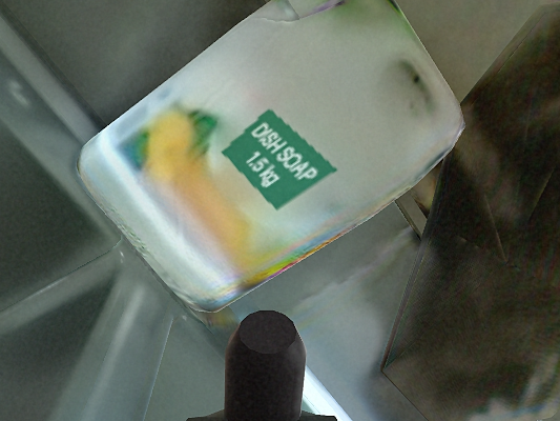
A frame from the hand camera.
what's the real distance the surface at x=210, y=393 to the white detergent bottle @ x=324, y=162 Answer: about 0.210 m
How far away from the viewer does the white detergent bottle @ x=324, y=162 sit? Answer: about 0.399 m
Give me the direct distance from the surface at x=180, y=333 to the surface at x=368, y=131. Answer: about 0.201 m
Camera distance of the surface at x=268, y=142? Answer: about 0.396 m
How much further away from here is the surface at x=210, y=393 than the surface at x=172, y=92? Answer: about 0.095 m
